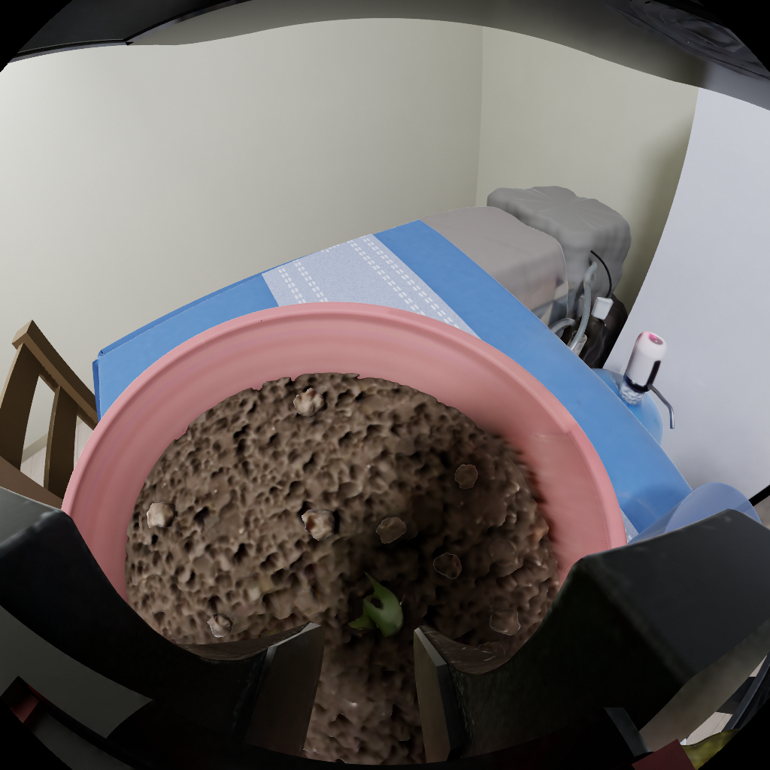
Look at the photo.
Q1. Please tell me how far I should go up or down in the gripper frame to center on the point at (124, 362).
A1. It's 6.8 cm up.

Q2. Please tell me how far I should go up or down in the gripper frame to center on the point at (123, 377).
A2. It's 5.2 cm up.

Q3. Estimate how much forward motion is left before the fingertips draw even with the small green seedling.
A3. About 4.3 cm along the axis.

Q4. Verify: TCP axis passes within 1.3 cm of the soil clod near (319, 528). Reply YES or NO.
A4. NO

Q5. From fingertips to the point at (199, 588), what's the distance?
A5. Estimated at 12.3 cm.

